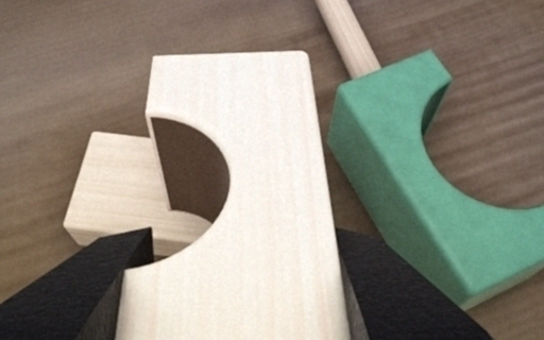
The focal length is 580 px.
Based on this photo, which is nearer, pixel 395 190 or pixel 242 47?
pixel 395 190

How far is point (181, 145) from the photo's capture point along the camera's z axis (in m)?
0.099

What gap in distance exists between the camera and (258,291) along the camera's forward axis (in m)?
0.072

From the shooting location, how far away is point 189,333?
0.069 metres

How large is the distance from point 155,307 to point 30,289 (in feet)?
0.048

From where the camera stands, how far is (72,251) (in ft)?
0.500

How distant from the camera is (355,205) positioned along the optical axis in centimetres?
16.0

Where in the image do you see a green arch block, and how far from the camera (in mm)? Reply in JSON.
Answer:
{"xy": [488, 258], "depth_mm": 122}

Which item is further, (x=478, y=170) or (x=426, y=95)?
(x=478, y=170)

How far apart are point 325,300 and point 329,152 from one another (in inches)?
3.89

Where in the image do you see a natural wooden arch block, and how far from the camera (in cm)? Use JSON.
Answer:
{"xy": [266, 203], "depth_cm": 8.2}

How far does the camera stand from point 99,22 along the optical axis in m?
0.188

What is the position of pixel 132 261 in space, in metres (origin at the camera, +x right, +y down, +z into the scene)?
(-0.019, 0.013, 0.079)

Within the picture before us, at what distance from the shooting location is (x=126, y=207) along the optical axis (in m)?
0.143

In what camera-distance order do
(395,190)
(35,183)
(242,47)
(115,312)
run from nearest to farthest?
1. (115,312)
2. (395,190)
3. (35,183)
4. (242,47)

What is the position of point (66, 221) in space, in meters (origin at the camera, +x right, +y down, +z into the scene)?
(-0.050, 0.013, 0.141)

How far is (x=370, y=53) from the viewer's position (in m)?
0.173

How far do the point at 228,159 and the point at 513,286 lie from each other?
0.323 ft
